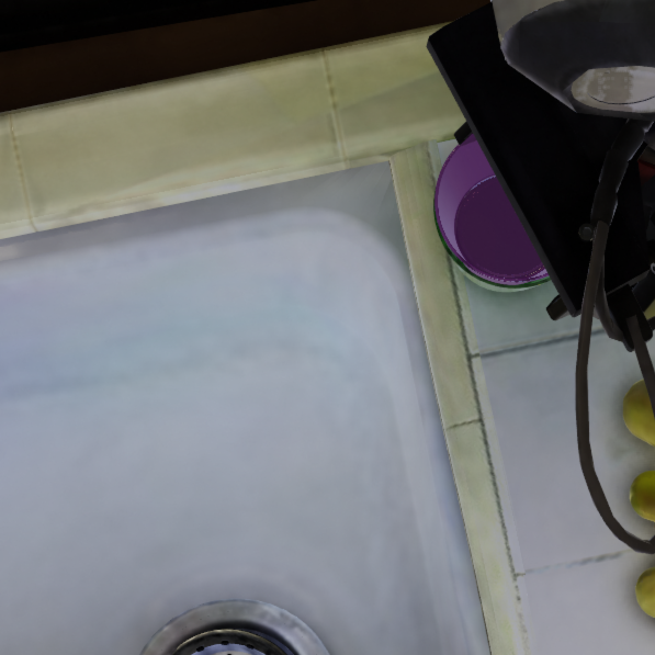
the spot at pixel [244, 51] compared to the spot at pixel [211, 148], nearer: the spot at pixel [211, 148]
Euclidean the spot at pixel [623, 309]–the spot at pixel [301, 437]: 0.52m
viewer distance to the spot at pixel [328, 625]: 2.27m
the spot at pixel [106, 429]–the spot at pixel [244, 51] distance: 0.81m
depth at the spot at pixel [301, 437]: 2.28m
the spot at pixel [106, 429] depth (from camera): 2.28m
